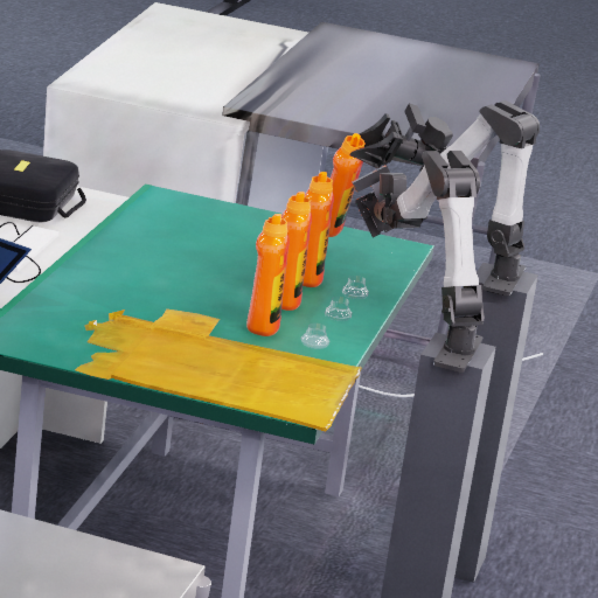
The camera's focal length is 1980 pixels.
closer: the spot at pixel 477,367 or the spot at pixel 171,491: The spot at pixel 477,367
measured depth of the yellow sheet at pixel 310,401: 4.19 m
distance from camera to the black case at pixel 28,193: 4.96 m
